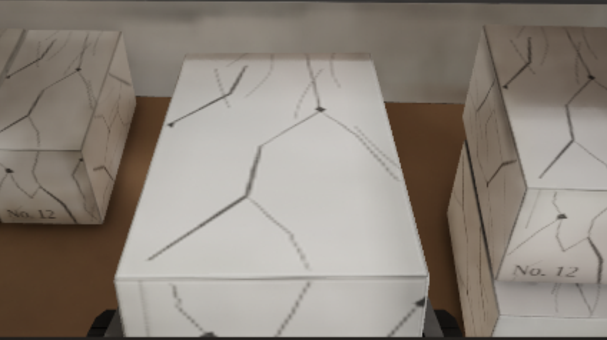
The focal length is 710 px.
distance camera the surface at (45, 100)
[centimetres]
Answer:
50.9
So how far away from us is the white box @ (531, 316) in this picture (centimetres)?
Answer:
38.4
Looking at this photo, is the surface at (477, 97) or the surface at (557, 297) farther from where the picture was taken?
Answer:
surface at (477, 97)
